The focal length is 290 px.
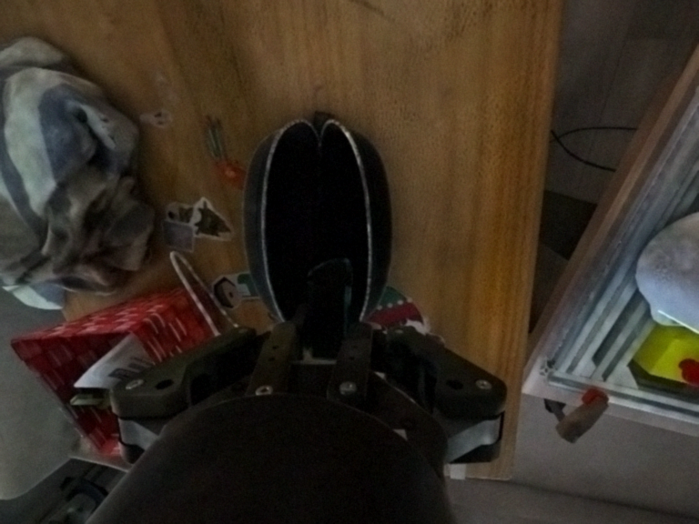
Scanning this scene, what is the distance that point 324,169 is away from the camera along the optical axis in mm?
228

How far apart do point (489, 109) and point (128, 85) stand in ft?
0.915

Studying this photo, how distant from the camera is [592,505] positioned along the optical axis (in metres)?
1.125

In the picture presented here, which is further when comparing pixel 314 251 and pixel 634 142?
pixel 634 142

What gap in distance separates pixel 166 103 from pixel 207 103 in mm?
37

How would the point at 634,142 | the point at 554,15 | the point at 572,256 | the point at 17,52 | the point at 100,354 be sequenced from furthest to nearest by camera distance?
the point at 572,256, the point at 634,142, the point at 100,354, the point at 17,52, the point at 554,15

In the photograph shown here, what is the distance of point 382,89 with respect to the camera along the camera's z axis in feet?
0.674

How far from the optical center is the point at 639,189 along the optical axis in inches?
15.74

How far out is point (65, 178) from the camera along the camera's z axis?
8.12 inches

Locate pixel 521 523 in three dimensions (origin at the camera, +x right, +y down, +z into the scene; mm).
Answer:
(671, 1023, 1125)

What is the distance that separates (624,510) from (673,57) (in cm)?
159.2

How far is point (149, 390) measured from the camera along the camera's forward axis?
0.308 ft

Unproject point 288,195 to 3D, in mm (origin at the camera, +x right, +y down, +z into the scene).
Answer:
(-50, -55, 236)

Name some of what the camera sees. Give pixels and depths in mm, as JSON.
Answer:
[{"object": "white cable", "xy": [181, 275], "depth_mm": 226}]

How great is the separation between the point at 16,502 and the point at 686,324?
204.9cm

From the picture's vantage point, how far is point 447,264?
9.66 inches

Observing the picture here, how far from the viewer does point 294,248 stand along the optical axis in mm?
252

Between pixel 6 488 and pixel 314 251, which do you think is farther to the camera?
pixel 6 488
